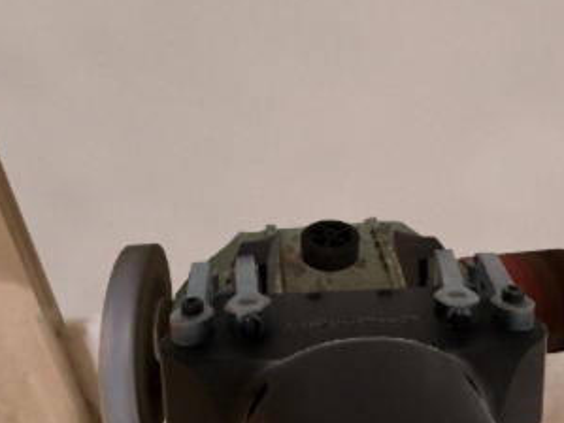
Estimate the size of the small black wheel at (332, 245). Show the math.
True size ≈ 4.0 cm
Opposite edges: (300, 245), (360, 245)
Size in pixels = 360 − 300 = 60 px
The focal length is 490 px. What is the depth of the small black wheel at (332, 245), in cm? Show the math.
Distance from the camera = focal length × true size ÷ size in pixels = 490 × 4.0 ÷ 60 = 32.7 cm
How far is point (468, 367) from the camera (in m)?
0.100
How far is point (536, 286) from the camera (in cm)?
35.7
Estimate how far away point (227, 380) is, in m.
0.102
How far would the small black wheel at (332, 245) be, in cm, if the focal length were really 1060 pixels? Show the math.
Distance from the camera = focal length × true size ÷ size in pixels = 1060 × 4.0 ÷ 60 = 70.7 cm
